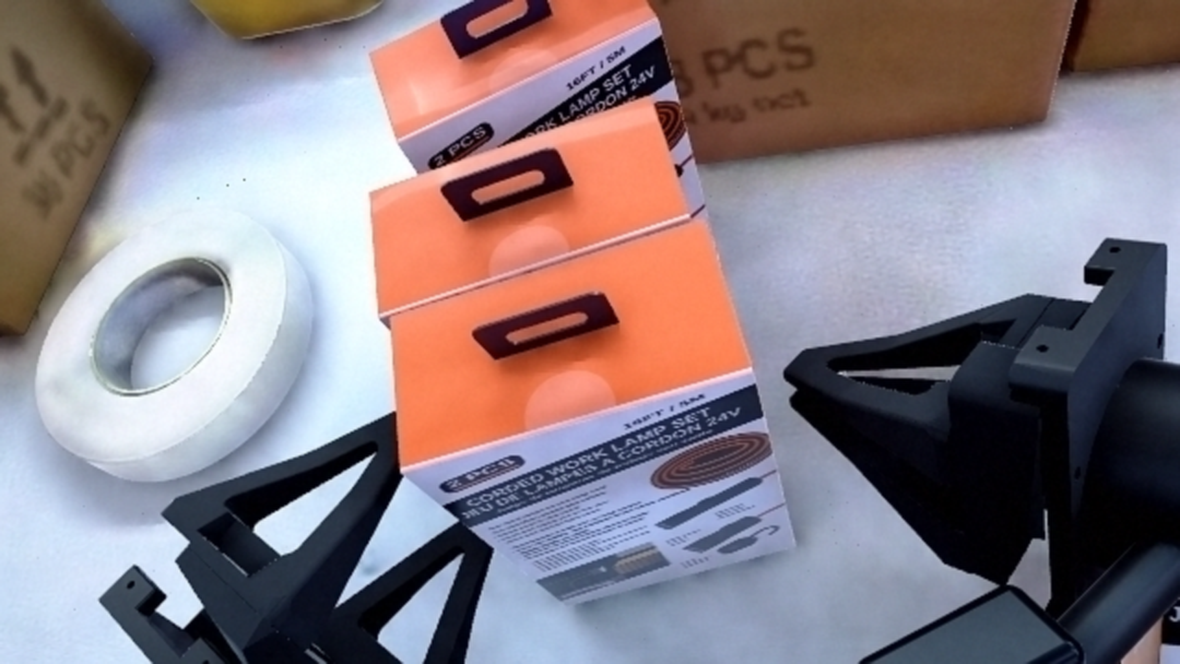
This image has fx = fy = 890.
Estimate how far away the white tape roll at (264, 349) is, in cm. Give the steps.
Physical size ~ 15.4 cm
Edge pixels: (71, 453), (281, 243)
Apparent size = sqrt((281 - 71)**2 + (453 - 243)**2) = 297 px
Distance from the camera = focal length * physical size / apparent size = 890 * 15.4 / 297 = 46.1 cm
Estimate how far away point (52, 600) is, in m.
0.46
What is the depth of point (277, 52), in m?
0.64
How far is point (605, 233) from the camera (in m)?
0.27
